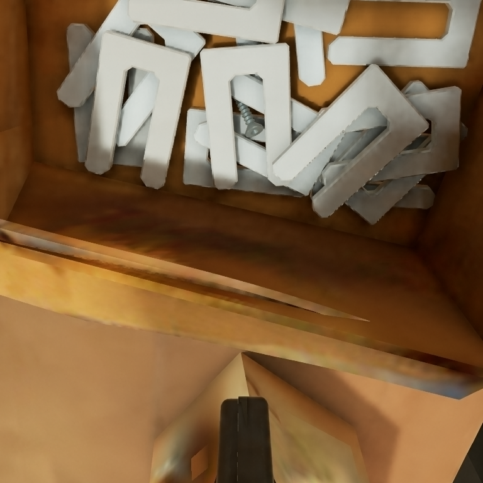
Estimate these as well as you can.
### Find the depth of the u-shaped packer located at (215,66).
Options: 162 mm | 108 mm | 72 mm | 48 mm
162 mm

### how far is the hand from the surface at (89,244) at the finger tips
Options: 61 mm | 32 mm
61 mm

### Are my finger tips less than 94 mm off from the surface at (25,360)?
Options: Yes | No
No

### How far away is the surface at (414,303) from the hand's fingertips?
Options: 71 mm | 18 mm | 29 mm | 45 mm
71 mm

### To point directly at the u-shaped packer located at (215,66), which way does the arm need to shift in the wrist camera view, upward or downward?
Options: down | up
up

